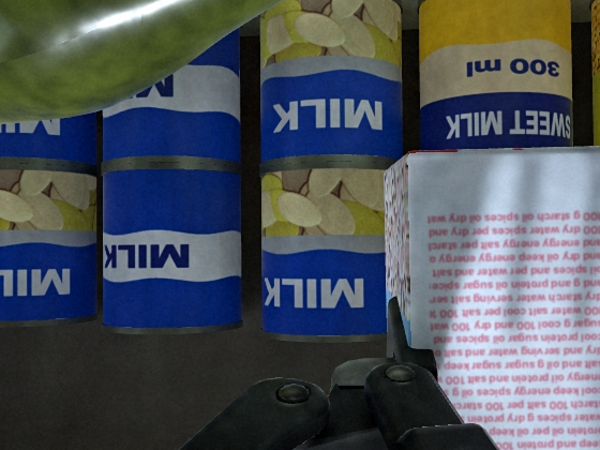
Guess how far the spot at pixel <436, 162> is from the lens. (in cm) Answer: 13.7 centimeters
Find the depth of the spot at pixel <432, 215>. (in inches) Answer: 5.4 inches
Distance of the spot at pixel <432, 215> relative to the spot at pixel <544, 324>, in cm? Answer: 2.9 centimeters
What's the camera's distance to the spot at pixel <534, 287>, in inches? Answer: 5.4 inches
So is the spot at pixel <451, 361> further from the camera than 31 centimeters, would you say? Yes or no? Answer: No
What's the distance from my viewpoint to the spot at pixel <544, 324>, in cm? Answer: 13.6 centimeters
